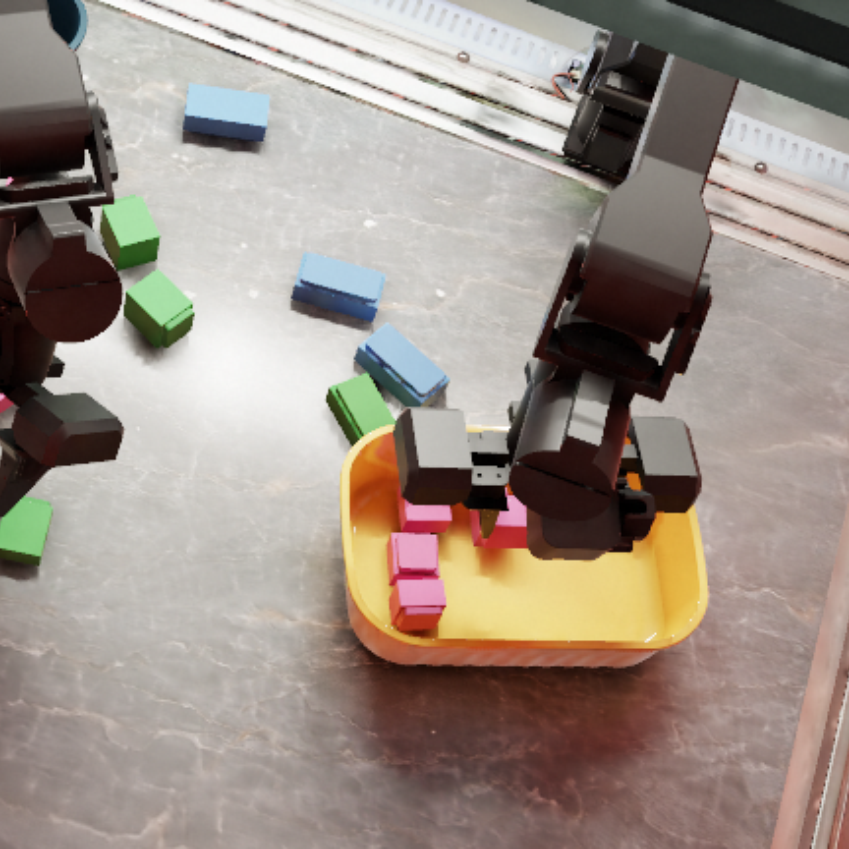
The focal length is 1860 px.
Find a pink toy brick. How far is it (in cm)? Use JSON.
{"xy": [405, 600], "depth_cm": 124.2}
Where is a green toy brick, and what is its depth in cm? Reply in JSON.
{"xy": [164, 321], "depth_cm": 133.0}
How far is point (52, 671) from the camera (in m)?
1.223
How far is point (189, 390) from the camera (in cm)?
134.1
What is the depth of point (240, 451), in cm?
132.1
